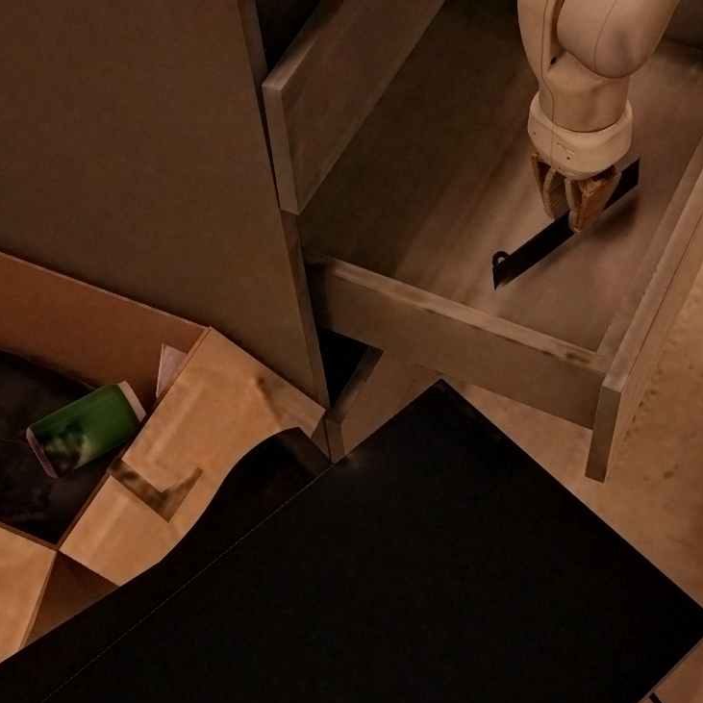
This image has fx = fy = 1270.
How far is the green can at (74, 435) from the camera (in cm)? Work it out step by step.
True size ≈ 12.2 cm
Edges: (37, 456), (138, 400)
Size in pixels = √((138 − 37)² + (456 − 400)²) = 115 px
Depth = focal length × true size / size in pixels = 1270 × 12.2 / 115 = 134.7 cm
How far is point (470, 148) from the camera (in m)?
1.404
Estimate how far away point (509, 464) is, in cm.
86.7
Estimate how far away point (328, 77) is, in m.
1.035
